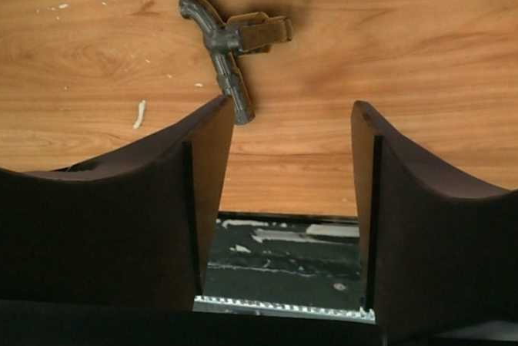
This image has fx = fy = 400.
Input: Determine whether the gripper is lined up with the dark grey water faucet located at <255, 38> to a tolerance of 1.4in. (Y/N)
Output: N
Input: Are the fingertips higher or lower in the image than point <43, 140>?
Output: The fingertips are higher in the image.
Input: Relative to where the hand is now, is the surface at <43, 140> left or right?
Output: Should be left.
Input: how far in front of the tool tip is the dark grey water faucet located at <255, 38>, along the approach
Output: It's 3in.
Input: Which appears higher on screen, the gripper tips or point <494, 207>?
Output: The gripper tips are higher in the picture.
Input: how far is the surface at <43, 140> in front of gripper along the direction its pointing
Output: The surface at <43, 140>: 4in.
